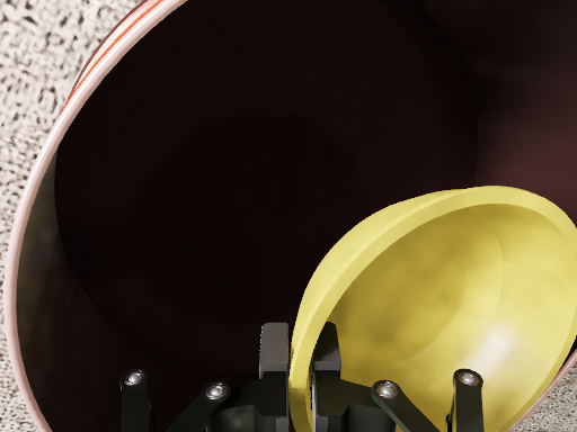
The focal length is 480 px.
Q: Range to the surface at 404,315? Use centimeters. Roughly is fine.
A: 17 cm
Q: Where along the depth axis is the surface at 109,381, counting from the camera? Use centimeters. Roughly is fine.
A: 19 cm
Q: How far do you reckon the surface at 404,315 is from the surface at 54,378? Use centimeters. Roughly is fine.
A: 12 cm
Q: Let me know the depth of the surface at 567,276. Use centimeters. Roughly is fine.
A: 15 cm
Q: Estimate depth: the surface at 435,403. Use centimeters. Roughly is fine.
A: 18 cm
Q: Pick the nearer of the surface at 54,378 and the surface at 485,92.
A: the surface at 54,378
